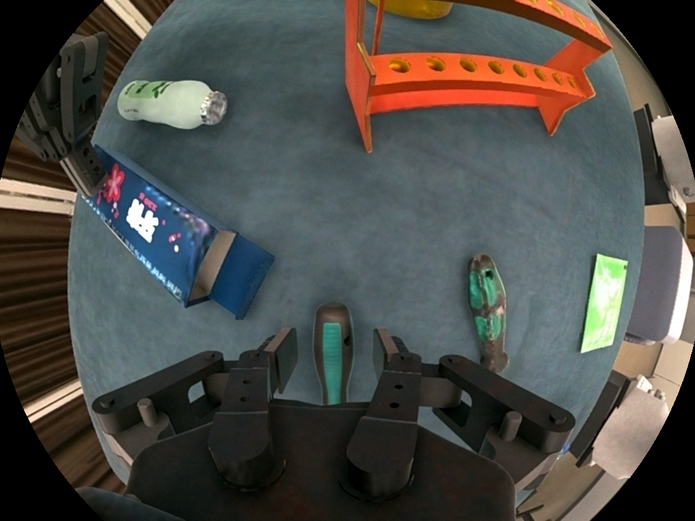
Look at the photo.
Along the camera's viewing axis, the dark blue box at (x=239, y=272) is 0.149 m out.
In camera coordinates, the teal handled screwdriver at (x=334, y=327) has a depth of 0.130 m.
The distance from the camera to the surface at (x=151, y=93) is 0.109 m.
